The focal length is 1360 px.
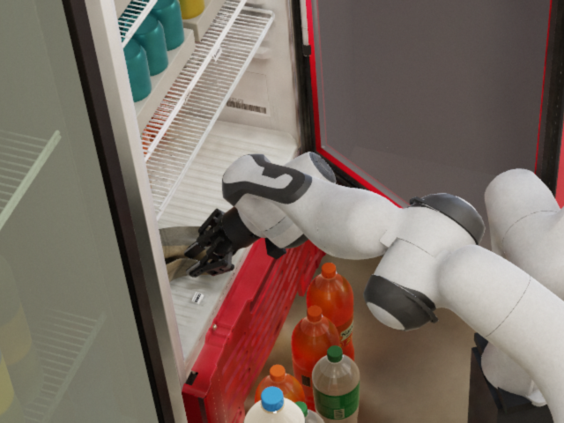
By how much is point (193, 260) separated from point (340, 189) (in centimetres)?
53.6

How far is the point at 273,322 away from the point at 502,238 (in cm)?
80.6

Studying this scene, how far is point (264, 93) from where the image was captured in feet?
9.095

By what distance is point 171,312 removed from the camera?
2351 mm

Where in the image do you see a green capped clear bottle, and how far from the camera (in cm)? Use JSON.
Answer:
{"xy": [338, 405], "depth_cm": 263.4}

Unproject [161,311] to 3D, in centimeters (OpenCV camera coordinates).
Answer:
(-20.5, 17.0, 232.3)

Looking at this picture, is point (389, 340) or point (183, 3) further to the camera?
point (389, 340)

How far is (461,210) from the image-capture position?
199.1 centimetres

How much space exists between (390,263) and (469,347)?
1.080m

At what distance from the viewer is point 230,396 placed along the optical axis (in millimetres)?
2653

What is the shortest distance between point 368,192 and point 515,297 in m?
0.290

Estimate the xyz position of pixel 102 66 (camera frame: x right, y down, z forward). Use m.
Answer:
(-0.254, -0.205, 1.935)

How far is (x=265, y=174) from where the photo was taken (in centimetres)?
222.4

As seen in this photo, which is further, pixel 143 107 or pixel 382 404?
pixel 382 404

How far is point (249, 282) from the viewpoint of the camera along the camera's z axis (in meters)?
2.649

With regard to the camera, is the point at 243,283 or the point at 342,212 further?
the point at 243,283

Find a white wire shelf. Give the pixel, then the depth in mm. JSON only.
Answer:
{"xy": [255, 48], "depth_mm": 2513}

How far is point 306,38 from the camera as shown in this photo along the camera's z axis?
2.608 meters

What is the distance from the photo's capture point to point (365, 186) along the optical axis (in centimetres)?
274.3
